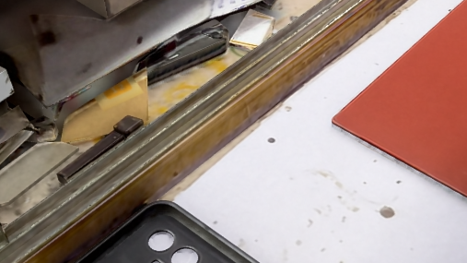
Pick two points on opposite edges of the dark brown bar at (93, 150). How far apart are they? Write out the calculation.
Physical size ≈ 5.4 cm
Edges: (57, 177), (139, 118)
Apparent size = √((139 - 57)² + (177 - 118)²) = 101 px
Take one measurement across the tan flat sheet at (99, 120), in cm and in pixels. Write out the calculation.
Physical size ≈ 5.4 cm
Edges: (64, 142), (147, 93)
Apparent size = √((147 - 64)² + (142 - 93)²) = 96 px
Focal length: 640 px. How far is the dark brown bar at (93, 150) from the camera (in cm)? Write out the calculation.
Distance from the camera = focal length × physical size / apparent size = 640 × 5.4 / 101 = 34.2 cm
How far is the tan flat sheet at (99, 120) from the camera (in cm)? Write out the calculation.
Distance from the camera = focal length × physical size / apparent size = 640 × 5.4 / 96 = 36.0 cm
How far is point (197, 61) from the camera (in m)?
0.399
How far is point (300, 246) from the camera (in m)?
0.335
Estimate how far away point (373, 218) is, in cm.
35.0
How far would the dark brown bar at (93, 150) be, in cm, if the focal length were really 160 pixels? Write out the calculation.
Distance from the camera = focal length × physical size / apparent size = 160 × 5.4 / 101 = 8.6 cm
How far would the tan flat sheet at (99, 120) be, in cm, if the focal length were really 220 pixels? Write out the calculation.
Distance from the camera = focal length × physical size / apparent size = 220 × 5.4 / 96 = 12.4 cm
